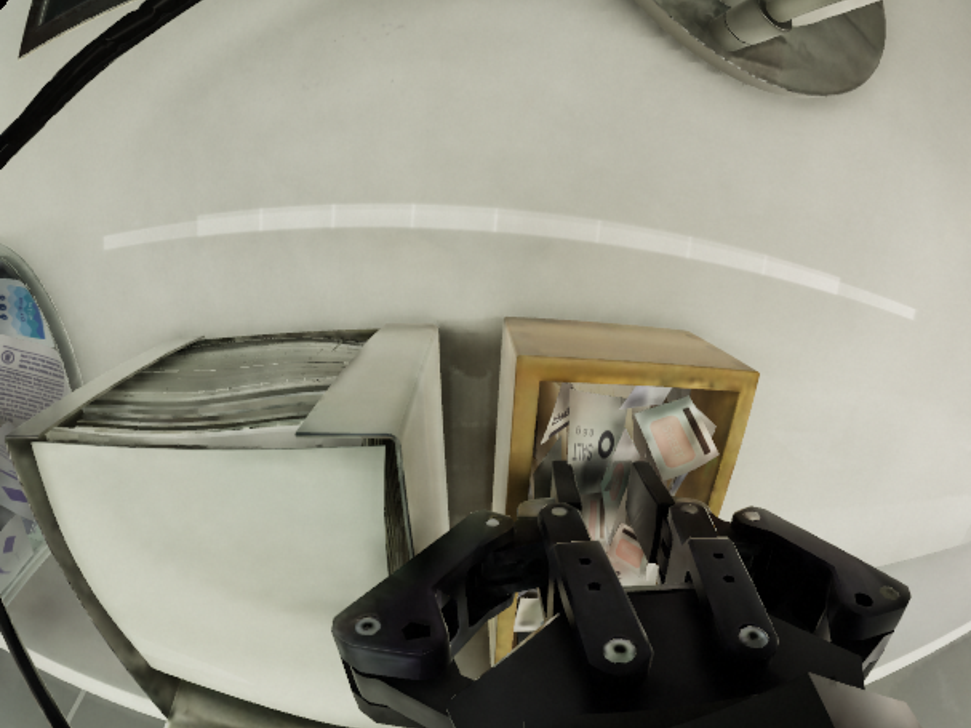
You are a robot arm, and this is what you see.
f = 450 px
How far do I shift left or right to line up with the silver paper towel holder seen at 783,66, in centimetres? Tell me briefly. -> My estimate is 8.8 cm right.
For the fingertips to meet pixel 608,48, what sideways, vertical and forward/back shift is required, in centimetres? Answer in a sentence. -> Move the gripper 0.7 cm right, 18.2 cm up and 3.3 cm forward.
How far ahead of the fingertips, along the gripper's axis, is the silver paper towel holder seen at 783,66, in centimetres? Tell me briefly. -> Roughly 2.4 cm ahead of the tips.
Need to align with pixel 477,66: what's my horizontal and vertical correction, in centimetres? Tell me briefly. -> You'd go 4.8 cm left and 16.9 cm up.
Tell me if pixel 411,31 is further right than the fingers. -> No
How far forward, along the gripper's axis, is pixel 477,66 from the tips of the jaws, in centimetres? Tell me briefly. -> It's 2.8 cm.
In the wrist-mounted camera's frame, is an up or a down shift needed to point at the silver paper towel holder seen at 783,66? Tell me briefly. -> Direction: up.
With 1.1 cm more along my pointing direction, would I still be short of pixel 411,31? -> Yes
